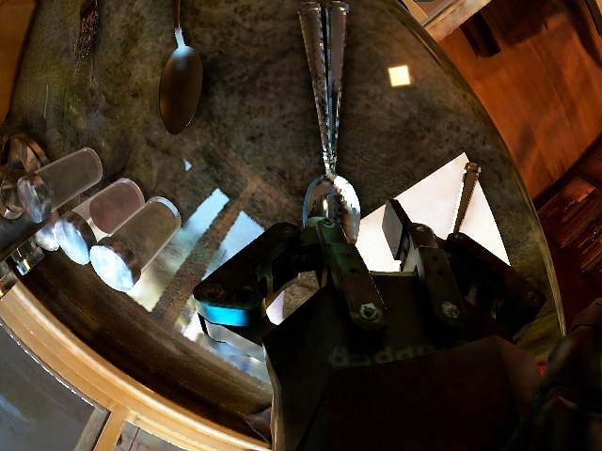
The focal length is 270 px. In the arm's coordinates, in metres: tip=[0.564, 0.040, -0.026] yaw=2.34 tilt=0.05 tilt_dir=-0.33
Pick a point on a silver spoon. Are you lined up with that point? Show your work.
Silver spoon: pixel (349, 202)
Going straight down, the gripper lands at: (355, 182)
Offset right in the picture ≈ -0.004 m
Offset up in the picture ≈ -0.013 m
Picture right, in the arm's axes = (cos(yaw), sin(yaw)) = (cos(2.34), sin(2.34)) = (-0.696, 0.718)
Picture up, in the arm's axes = (-sin(yaw), cos(yaw)) = (-0.718, -0.696)
Move = offset right · picture right + offset up · picture up = -0.004 · (-0.696, 0.718) + (-0.013) · (-0.718, -0.696) = (0.012, 0.006) m
Target = tip + move = (0.564, 0.040) + (0.012, 0.006) = (0.576, 0.046) m
Distance to move = √(0.012² + 0.006²) = 0.013 m
Lined up (within 0.02 m)? 0.013 < 0.02, so yes
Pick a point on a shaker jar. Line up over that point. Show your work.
Shaker jar: pixel (157, 214)
Going straight down, the gripper lands at: (355, 182)
Offset right in the picture ≈ -0.165 m
Offset up in the picture ≈ -0.027 m
Picture right, in the arm's axes = (cos(yaw), sin(yaw)) = (cos(2.34), sin(2.34)) = (-0.696, 0.718)
Picture up, in the arm's axes = (-sin(yaw), cos(yaw)) = (-0.718, -0.696)
Move = offset right · picture right + offset up · picture up = -0.165 · (-0.696, 0.718) + (-0.027) · (-0.718, -0.696) = (0.134, -0.100) m
Target = tip + move = (0.564, 0.040) + (0.134, -0.100) = (0.698, -0.060) m
Distance to move = √(0.134² + (-0.100)²) = 0.167 m
Already lined up (within 0.02 m)? 0.167 ≥ 0.02, so no
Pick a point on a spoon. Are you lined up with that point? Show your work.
Spoon: pixel (337, 12)
Going straight down, the gripper lands at: (355, 182)
Offset right in the picture ≈ -0.021 m
Offset up in the picture ≈ 0.128 m
Picture right, in the arm's axes = (cos(yaw), sin(yaw)) = (cos(2.34), sin(2.34)) = (-0.696, 0.718)
Picture up, in the arm's axes = (-sin(yaw), cos(yaw)) = (-0.718, -0.696)
Move = offset right · picture right + offset up · picture up = -0.021 · (-0.696, 0.718) + 0.128 · (-0.718, -0.696) = (-0.077, -0.104) m
Target = tip + move = (0.564, 0.040) + (-0.077, -0.104) = (0.487, -0.064) m
Distance to move = √((-0.077)² + (-0.104)²) = 0.129 m
Lined up (within 0.02 m)? 0.129 ≥ 0.02, so no
